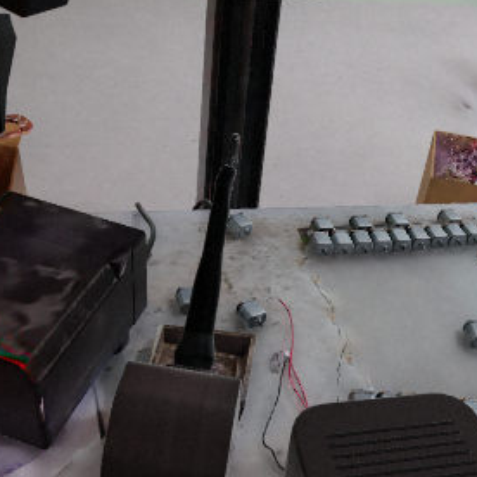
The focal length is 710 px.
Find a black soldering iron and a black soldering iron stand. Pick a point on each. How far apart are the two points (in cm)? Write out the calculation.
Black soldering iron: pixel (199, 348), depth ≈ 44.3 cm
Black soldering iron stand: pixel (156, 474), depth ≈ 38.5 cm
Offset across the image ≈ 6.1 cm
Depth offset = 44.3 - 38.5 = 5.8 cm
Total distance = √(offset across the image² + depth offset²) = √(6.1² + 5.8²) = 8.4 cm
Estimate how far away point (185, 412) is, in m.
0.388
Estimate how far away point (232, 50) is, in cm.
111.3
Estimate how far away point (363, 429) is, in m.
0.407
